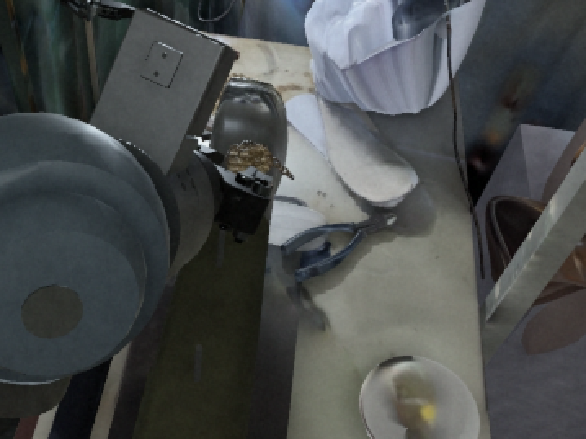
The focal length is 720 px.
Along the camera's viewing axis, the white bag at column 369, row 12 is 91.3 cm out.
From where the picture was taken, the white container at column 399, row 392 is about 76.3 cm away.
The image puts the diagonal cutters at column 317, row 268 at a depth of 85.3 cm.
Relative to the camera, the insole at column 346, row 126 is deeper than the spot at column 75, row 271 by 80.4 cm.
In the real scene, the white bag at column 369, row 12 and the diagonal cutters at column 317, row 268 are separated by 33.0 cm, point to point.
The distance from the camera to the spot at column 10, row 234 comes out to 20.7 cm.
